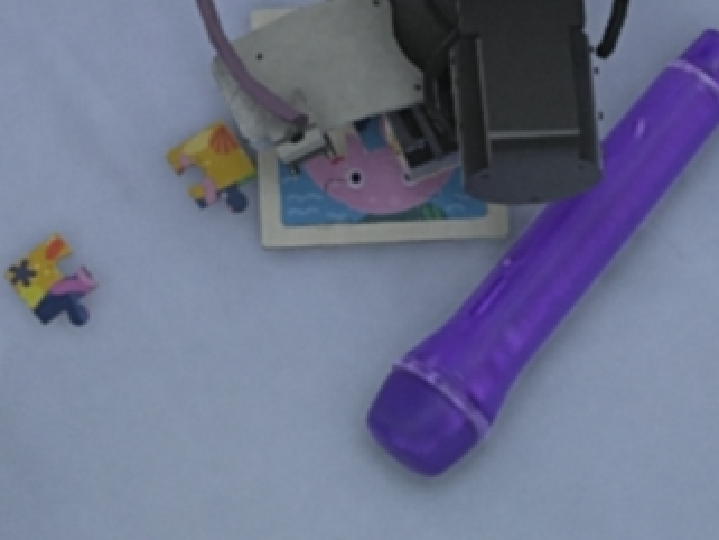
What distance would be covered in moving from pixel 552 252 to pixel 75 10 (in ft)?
0.806

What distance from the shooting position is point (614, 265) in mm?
2469

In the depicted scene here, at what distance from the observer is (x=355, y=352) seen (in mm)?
2460

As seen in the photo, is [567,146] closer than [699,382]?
Yes

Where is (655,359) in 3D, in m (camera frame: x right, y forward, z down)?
(0.130, 2.459, 0.039)

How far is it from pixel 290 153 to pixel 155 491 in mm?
218

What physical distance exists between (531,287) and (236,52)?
0.224 meters

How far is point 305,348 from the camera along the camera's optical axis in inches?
96.86

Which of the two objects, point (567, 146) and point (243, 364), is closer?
point (567, 146)

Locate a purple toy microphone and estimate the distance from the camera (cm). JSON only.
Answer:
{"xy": [563, 258], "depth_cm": 242.7}

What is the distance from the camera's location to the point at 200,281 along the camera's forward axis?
2467 millimetres

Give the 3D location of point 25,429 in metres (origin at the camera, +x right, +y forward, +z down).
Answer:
(-0.146, 2.452, 0.070)

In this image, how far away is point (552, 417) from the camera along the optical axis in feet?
8.049

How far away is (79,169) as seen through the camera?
2.478 m

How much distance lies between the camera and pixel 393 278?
8.095 ft

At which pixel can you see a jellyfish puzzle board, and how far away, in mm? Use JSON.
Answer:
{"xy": [437, 227], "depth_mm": 2467}

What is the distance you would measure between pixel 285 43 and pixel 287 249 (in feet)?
0.549

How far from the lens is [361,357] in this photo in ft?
8.069
